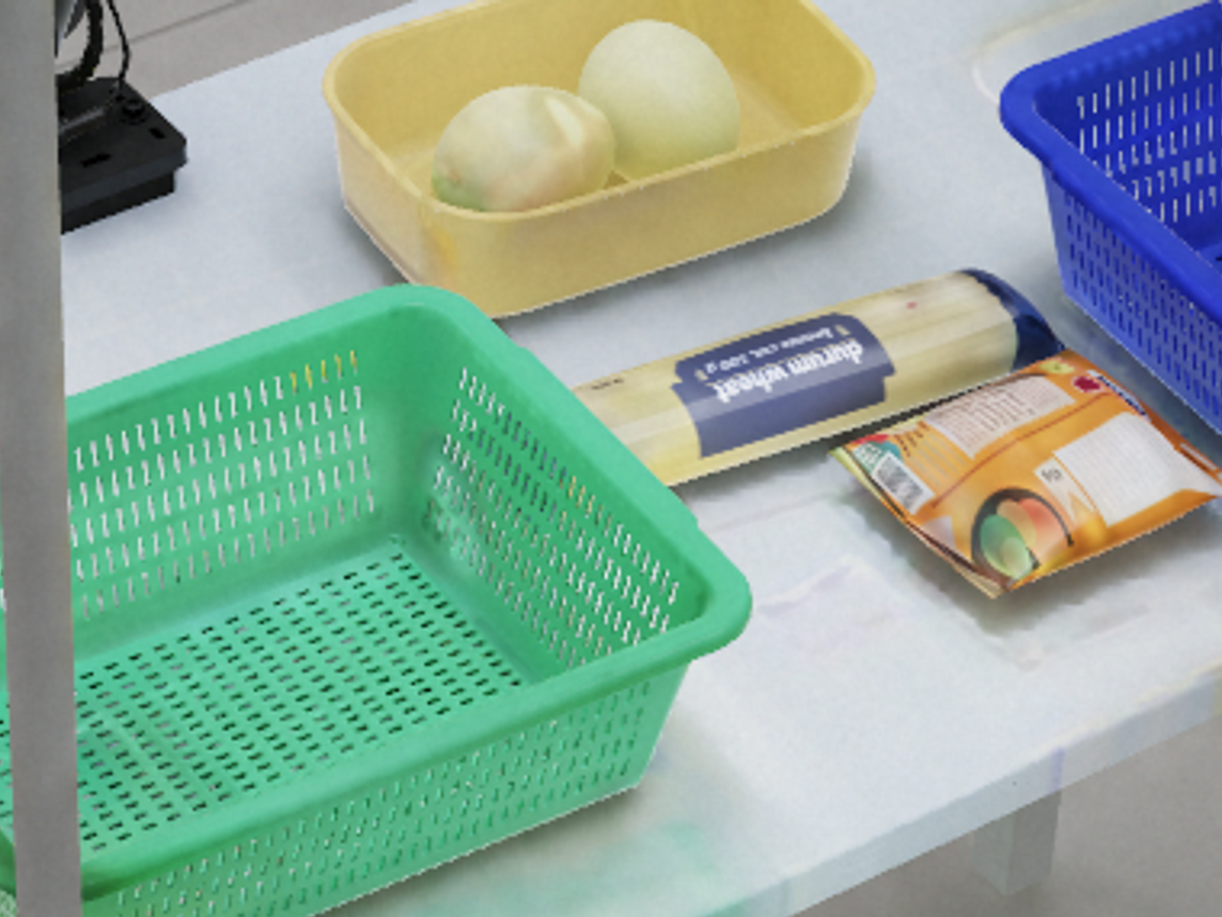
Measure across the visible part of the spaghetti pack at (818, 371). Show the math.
Real size ≈ 5.8 cm
Endpoints: (801, 315), (838, 433)
Size in the image = √((838 - 801)² + (433 - 315)²) = 124 px
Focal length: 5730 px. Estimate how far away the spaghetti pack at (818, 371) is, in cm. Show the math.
Depth = focal length · real size / size in the image = 5730 · 5.8 / 124 = 268.0 cm
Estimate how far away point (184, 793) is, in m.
2.360
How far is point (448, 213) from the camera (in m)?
2.557
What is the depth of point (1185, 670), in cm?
245.7
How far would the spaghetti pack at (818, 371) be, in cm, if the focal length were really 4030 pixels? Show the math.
Depth = focal length · real size / size in the image = 4030 · 5.8 / 124 = 188.5 cm
